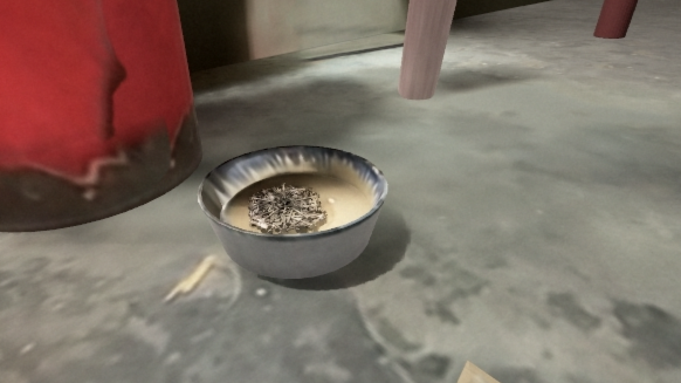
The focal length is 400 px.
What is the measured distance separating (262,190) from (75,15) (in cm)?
12.8

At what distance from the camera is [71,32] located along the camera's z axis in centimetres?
19.1

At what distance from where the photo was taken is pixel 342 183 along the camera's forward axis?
247 mm

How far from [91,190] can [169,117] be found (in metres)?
0.065

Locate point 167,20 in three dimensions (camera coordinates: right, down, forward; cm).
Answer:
(-10.7, -10.5, 24.1)

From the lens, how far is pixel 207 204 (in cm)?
20.3

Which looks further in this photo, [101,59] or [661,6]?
[661,6]

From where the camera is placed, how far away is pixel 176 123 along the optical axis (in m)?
0.260

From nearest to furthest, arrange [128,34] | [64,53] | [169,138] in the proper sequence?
[64,53] → [128,34] → [169,138]

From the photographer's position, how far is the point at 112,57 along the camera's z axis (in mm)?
209

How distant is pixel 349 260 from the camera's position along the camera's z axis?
0.661ft

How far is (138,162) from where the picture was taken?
23.9cm

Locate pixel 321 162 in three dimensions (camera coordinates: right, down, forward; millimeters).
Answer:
(-13, -19, 256)

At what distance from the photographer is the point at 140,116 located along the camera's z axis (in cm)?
23.2

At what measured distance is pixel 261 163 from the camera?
0.251 meters

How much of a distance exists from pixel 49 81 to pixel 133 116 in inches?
1.77

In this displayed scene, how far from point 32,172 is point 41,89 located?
1.87 inches

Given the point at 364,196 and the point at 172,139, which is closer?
the point at 364,196

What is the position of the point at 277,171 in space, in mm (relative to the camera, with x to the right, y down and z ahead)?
(-42, -13, 256)

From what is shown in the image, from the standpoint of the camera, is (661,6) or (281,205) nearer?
(281,205)

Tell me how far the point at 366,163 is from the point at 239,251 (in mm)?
92

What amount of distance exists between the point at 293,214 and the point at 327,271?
0.039 m

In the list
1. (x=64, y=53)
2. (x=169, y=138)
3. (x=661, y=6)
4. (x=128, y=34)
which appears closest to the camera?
(x=64, y=53)
